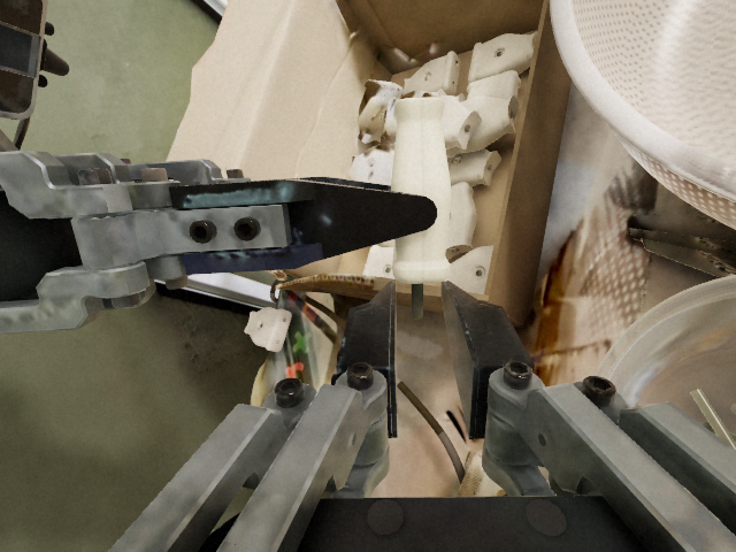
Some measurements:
**which of the cord at (420,407) and the surface at (467,350) does the camera see from farther away
Answer in a sentence.**
Of the cord at (420,407) and the surface at (467,350), the more remote from the camera is the cord at (420,407).

**Which lies at a shorter distance from the camera: the white plastic housing at (421,165) or the surface at (531,138)? Answer in a sentence.**
Looking at the white plastic housing at (421,165) and the surface at (531,138), what sits nearer the lens is the white plastic housing at (421,165).

**Camera-to-surface at (511,176) range, in centimeters? Answer in a sentence.**
Seen from the camera, the surface at (511,176) lies at a depth of 17.6 centimetres.

**Which sits in front relative to the camera, the surface at (289,89) or the surface at (349,363)? Answer in a sentence.**
Between the surface at (289,89) and the surface at (349,363), the one more in the foreground is the surface at (349,363).

**How far back from the lens is the surface at (230,39), in centimeters? Answer in a sentence.**
Measured from the camera, the surface at (230,39) is 30.9 centimetres away.

**Depth of the surface at (96,290) from the viewer, in centimeters? Answer in a sentence.**
The distance between the camera and the surface at (96,290) comes out to 7.9 centimetres.

**what's the real distance the surface at (511,176) to the cord at (420,407)
In centimeters, please. Answer in a sentence.**
Measured in 3D, the distance from the surface at (511,176) to the cord at (420,407) is 13.6 centimetres.

